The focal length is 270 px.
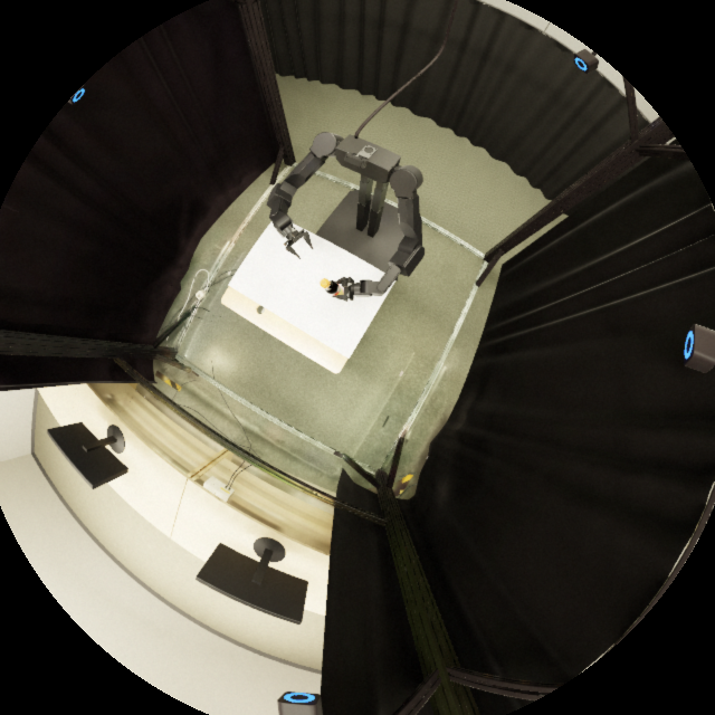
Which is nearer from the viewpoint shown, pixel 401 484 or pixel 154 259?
pixel 154 259

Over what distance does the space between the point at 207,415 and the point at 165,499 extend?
86.6 centimetres

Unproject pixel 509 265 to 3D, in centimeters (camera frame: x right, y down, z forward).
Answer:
(128.3, -77.6, 190.1)

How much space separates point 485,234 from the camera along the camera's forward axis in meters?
2.094

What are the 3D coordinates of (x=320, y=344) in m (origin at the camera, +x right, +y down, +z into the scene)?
(-0.194, -0.067, 1.374)

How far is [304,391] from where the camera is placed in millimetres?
2004

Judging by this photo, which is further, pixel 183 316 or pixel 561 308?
pixel 183 316

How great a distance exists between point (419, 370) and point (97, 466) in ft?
7.576

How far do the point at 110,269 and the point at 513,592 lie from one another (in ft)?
8.101

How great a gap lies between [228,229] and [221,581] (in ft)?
8.375

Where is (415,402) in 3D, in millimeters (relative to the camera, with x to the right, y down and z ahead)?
(450, 354, 2035)

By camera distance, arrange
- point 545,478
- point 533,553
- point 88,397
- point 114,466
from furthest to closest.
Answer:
point 88,397 → point 114,466 → point 545,478 → point 533,553

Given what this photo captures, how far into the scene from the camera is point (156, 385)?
76.76 inches

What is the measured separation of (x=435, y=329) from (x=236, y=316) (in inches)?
63.17

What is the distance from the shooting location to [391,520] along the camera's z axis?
49.29 inches

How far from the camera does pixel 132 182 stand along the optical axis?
892 mm

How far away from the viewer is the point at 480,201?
2.103 metres

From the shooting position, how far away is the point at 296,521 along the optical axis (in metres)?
1.474

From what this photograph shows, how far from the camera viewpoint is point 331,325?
1.357m

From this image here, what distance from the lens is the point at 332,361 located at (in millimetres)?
1375

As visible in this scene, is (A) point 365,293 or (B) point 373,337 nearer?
(A) point 365,293

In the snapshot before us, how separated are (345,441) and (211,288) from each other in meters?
1.694

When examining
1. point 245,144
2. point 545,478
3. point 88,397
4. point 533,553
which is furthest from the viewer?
point 245,144
